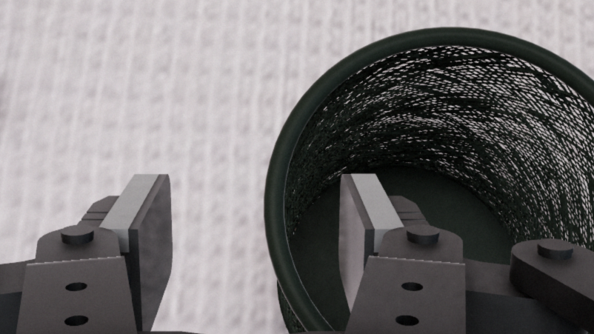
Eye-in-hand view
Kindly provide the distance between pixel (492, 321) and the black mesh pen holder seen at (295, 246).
6.2 inches
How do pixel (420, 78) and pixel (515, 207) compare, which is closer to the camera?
pixel (420, 78)
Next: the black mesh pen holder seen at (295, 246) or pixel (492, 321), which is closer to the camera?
pixel (492, 321)
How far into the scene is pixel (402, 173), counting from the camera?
11.0 inches
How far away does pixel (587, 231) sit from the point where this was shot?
8.4 inches
